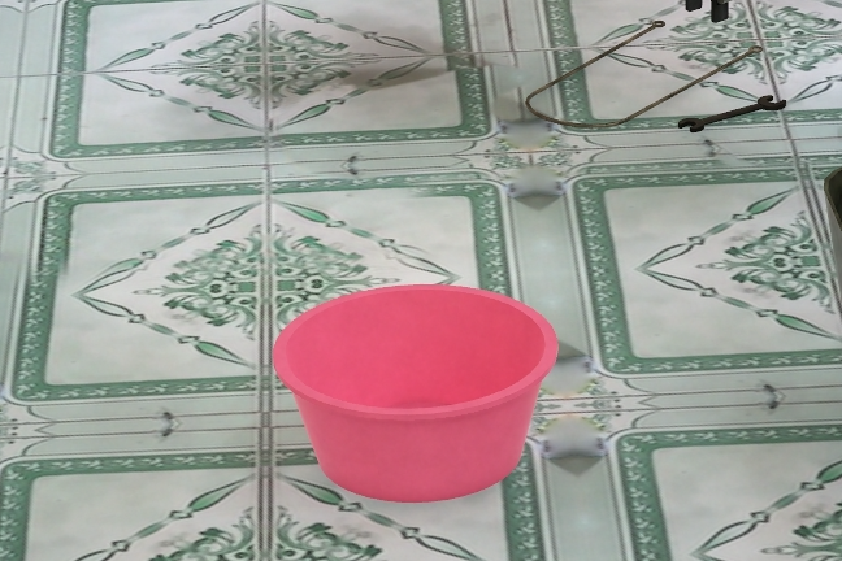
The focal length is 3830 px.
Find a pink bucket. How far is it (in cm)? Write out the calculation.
Pixel: (422, 404)
Edge pixels: (292, 393), (539, 393)
Apparent span = 539 - 292 = 247 px
Actual span ≈ 23.7 cm
Depth = focal length · actual span / apparent span = 3830 · 23.7 / 247 = 367.5 cm
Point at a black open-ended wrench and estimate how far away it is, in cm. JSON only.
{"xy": [767, 105], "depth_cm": 445.7}
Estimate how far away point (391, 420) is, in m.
3.598
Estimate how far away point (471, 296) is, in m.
3.806
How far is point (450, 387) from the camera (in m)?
3.833
